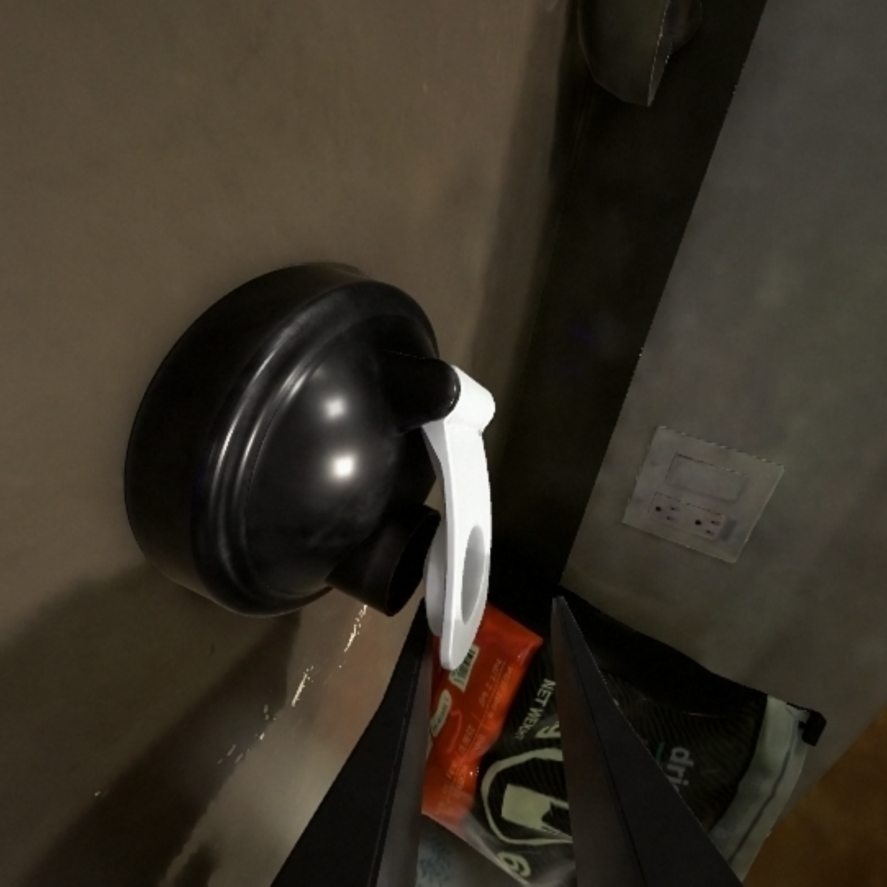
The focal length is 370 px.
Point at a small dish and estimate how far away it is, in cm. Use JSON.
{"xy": [635, 48], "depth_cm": 19.8}
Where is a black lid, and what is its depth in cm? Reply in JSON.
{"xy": [243, 415], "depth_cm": 6.5}
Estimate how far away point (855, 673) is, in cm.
36.6
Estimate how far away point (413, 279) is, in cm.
13.9
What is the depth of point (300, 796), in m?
0.185
